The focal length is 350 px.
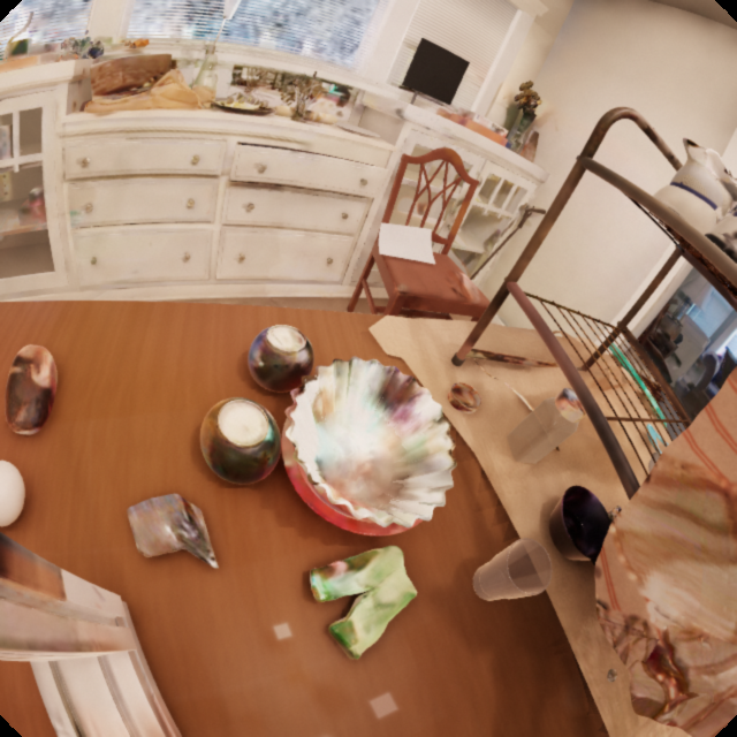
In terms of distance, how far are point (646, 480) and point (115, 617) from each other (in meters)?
0.383

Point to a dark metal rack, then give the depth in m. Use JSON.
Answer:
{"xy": [597, 417], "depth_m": 0.258}

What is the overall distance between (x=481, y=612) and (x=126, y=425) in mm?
372

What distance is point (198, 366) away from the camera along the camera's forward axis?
13.55 inches

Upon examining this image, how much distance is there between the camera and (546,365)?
0.525 m

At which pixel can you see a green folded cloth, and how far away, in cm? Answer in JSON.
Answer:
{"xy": [339, 583], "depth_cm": 22.8}

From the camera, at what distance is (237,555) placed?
23.3 centimetres

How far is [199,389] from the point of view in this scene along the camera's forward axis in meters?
0.326

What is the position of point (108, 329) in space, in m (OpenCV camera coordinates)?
(-0.305, -0.045, 0.329)

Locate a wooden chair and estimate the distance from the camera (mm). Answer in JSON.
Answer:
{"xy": [410, 290], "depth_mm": 1284}

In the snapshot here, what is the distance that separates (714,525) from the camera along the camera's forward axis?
0.437 ft

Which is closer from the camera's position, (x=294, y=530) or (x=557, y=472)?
(x=294, y=530)

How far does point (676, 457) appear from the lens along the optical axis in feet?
0.586

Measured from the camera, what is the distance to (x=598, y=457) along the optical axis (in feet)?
1.454

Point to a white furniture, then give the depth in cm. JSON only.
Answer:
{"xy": [291, 199], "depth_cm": 135.5}

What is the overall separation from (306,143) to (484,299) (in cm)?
100.4

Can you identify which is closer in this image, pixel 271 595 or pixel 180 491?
pixel 271 595

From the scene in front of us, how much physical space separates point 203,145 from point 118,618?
1.379m

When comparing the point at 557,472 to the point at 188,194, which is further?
the point at 188,194

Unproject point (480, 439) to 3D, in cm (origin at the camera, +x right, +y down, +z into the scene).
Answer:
(13.5, 8.5, 39.9)

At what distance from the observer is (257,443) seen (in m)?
0.250
